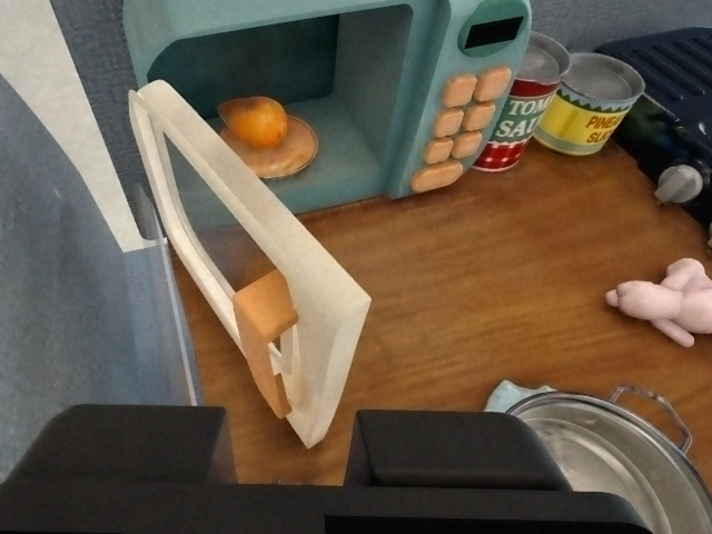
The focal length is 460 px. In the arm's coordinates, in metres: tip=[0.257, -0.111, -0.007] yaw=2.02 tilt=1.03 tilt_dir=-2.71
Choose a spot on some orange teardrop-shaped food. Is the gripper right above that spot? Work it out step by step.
Orange teardrop-shaped food: at (269, 124)
Going straight down, the gripper lands at: (288, 522)
Gap right in the picture ≈ -0.020 m
Gap up in the picture ≈ 0.225 m
Picture right, in the arm's axes = (cos(yaw), sin(yaw)) = (cos(2.02), sin(2.02)) = (-0.434, 0.901)
Picture up, in the arm's axes = (-sin(yaw), cos(yaw)) = (-0.901, -0.434)
Move = gap right × picture right + gap up × picture up = -0.020 × (-0.434, 0.901) + 0.225 × (-0.901, -0.434) = (-0.194, -0.116) m
Target = tip + move = (0.257, -0.111) + (-0.194, -0.116) = (0.063, -0.227) m
Distance to move = √((-0.194)² + (-0.116)²) = 0.226 m
Lined up (within 0.02 m)? 0.226 ≥ 0.02, so no
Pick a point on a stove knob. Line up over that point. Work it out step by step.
Stove knob: at (675, 190)
Going straight down, the gripper lands at: (288, 522)
Gap right in the picture ≈ 0.283 m
Gap up in the picture ≈ 0.222 m
Picture right, in the arm's axes = (cos(yaw), sin(yaw)) = (cos(2.02), sin(2.02)) = (-0.434, 0.901)
Picture up, in the arm's axes = (-sin(yaw), cos(yaw)) = (-0.901, -0.434)
Move = gap right × picture right + gap up × picture up = 0.283 × (-0.434, 0.901) + 0.222 × (-0.901, -0.434) = (-0.323, 0.159) m
Target = tip + move = (0.257, -0.111) + (-0.323, 0.159) = (-0.066, 0.048) m
Distance to move = √((-0.323)² + 0.159²) = 0.360 m
Lined up before moving (within 0.02 m)? 0.360 ≥ 0.02, so no
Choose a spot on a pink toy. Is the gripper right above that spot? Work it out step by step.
Pink toy: at (704, 309)
Going straight down, the gripper lands at: (288, 522)
Gap right in the picture ≈ 0.244 m
Gap up in the picture ≈ 0.115 m
Picture right, in the arm's axes = (cos(yaw), sin(yaw)) = (cos(2.02), sin(2.02)) = (-0.434, 0.901)
Picture up, in the arm's axes = (-sin(yaw), cos(yaw)) = (-0.901, -0.434)
Move = gap right × picture right + gap up × picture up = 0.244 × (-0.434, 0.901) + 0.115 × (-0.901, -0.434) = (-0.210, 0.170) m
Target = tip + move = (0.257, -0.111) + (-0.210, 0.170) = (0.047, 0.059) m
Distance to move = √((-0.210)² + 0.170²) = 0.270 m
Lined up (within 0.02 m)? 0.270 ≥ 0.02, so no
